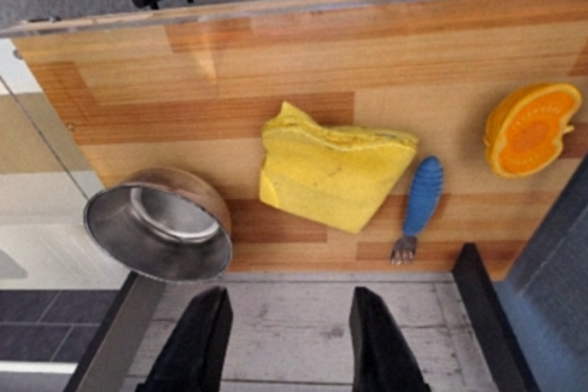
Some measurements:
does the gripper need to shift left to line up with the orange toy food no
I want to know the distance between the gripper fingertips and the metal bowl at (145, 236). Give it in centimeters. Answer in a sentence. The separation between the fingertips and the metal bowl measures 23.0 cm.
How far to the left or right of where the gripper is pointing is the yellow napkin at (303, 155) (centimeters)? Answer in a sentence. Taken left-right from the claw, the yellow napkin is located 0.8 cm right.
Relative to the gripper, is the fork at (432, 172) on the left? no
